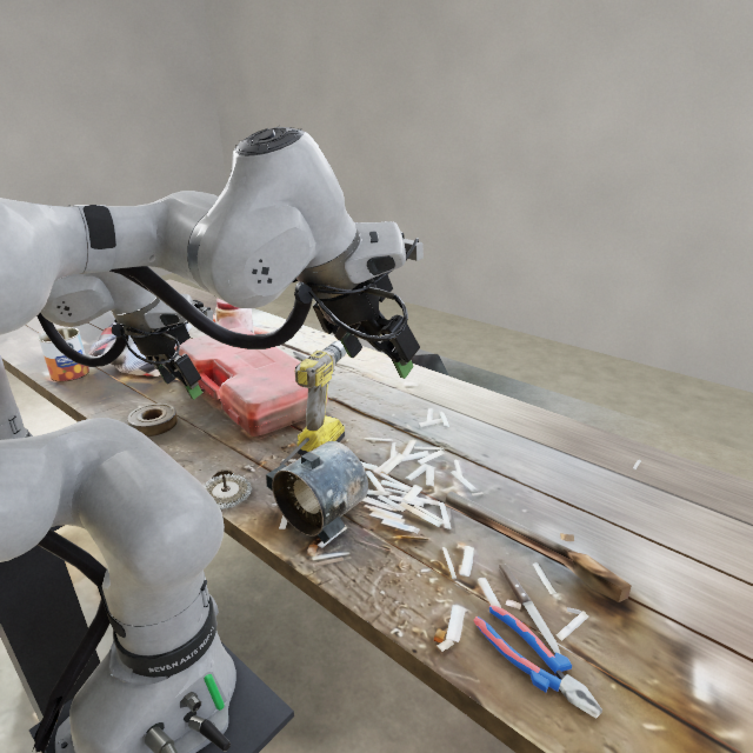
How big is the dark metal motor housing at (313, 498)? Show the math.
True size ≈ 18.1 cm
Endpoints: (282, 515), (365, 471)
Size in the image = √((365 − 282)² + (515 − 471)²) = 94 px
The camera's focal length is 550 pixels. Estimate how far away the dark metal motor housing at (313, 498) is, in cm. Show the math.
Depth = focal length × true size / size in the image = 550 × 18.1 / 94 = 105.9 cm
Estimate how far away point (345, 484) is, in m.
0.990
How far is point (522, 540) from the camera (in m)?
0.978
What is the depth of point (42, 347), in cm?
153.1
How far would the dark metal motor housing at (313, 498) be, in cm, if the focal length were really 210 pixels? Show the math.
Depth = focal length × true size / size in the image = 210 × 18.1 / 94 = 40.4 cm
